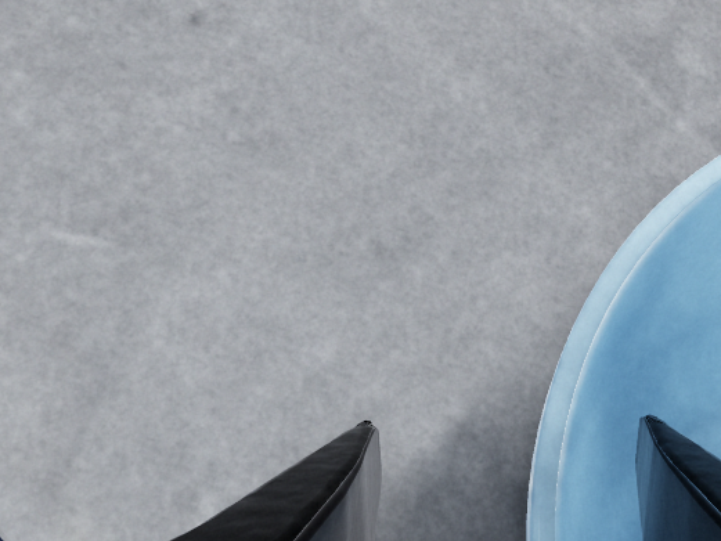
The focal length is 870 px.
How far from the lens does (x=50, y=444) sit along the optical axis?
15.4 cm

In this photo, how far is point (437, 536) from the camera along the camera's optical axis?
0.148 meters

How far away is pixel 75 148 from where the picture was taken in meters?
0.172

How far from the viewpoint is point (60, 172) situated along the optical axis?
17.1 centimetres

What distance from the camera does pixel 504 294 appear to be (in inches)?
6.43

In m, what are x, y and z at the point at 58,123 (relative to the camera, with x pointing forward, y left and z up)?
(0.174, 0.053, 0.025)

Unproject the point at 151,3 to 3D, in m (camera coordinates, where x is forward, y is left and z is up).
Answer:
(0.183, 0.038, 0.050)

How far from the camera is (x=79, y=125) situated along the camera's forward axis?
174 mm

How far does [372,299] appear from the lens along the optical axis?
0.163m

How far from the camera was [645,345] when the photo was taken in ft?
0.448

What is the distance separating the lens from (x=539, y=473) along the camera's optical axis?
0.094 meters

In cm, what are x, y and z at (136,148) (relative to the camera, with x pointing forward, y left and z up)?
(17.3, 3.9, 2.1)
